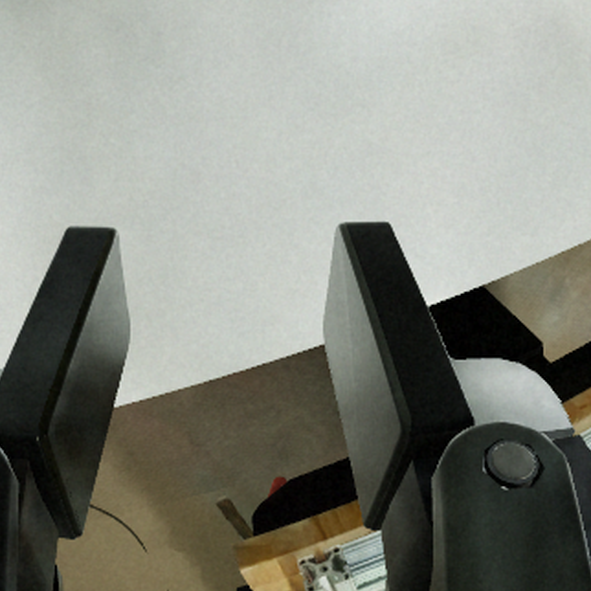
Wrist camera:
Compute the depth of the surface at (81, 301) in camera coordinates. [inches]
approx. 2.5 inches

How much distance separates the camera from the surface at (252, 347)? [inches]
approx. 13.9 inches

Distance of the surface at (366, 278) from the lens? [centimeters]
approx. 7.0 centimeters

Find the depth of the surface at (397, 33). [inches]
approx. 11.2 inches

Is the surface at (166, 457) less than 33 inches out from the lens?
nope

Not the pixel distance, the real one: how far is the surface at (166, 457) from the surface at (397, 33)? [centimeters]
approx. 124.6 centimeters

